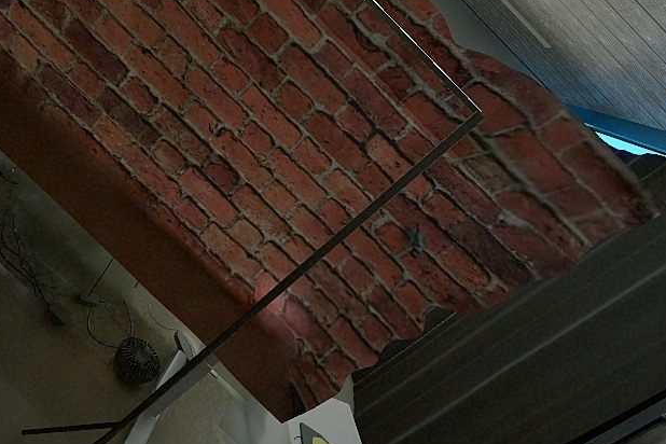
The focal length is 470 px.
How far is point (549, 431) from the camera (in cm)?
185.8
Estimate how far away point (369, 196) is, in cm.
123.5
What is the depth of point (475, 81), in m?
1.099
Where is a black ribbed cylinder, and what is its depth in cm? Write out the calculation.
Pixel: (129, 357)
Endpoints: (118, 345), (152, 380)
Span in pixels = √((152 - 118)² + (380 - 345)²) = 49 px
Real span ≈ 19.8 cm
Distance = focal length × real span / span in pixels = 470 × 19.8 / 49 = 189.9 cm
